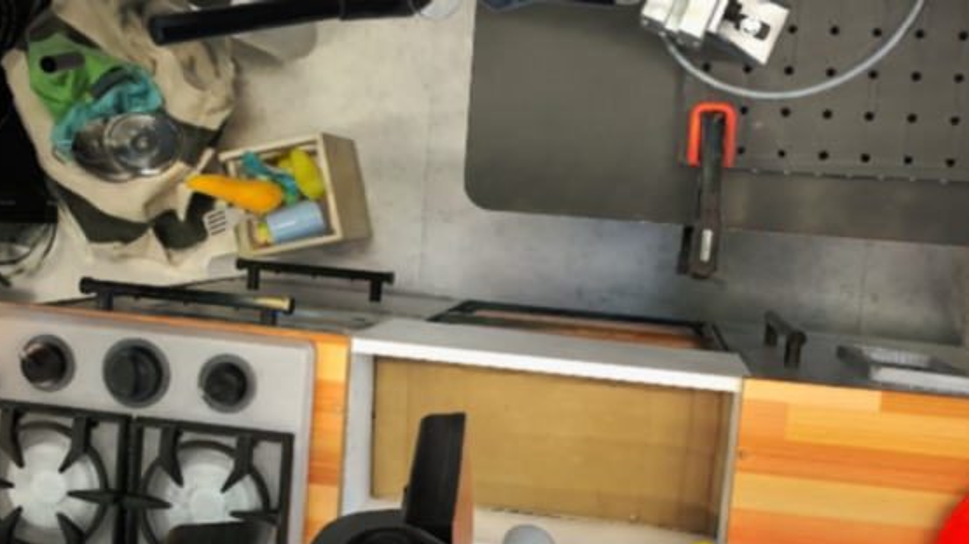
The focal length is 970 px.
Give the along-axis distance from the fingertip plane to point (x=46, y=65).
30.2 cm
can u tell if point (x=46, y=65) is left or right of gripper
Left
As viewed from the wrist camera, by how much is point (x=46, y=65) above or below the gripper's line?
Up: 4.0 cm
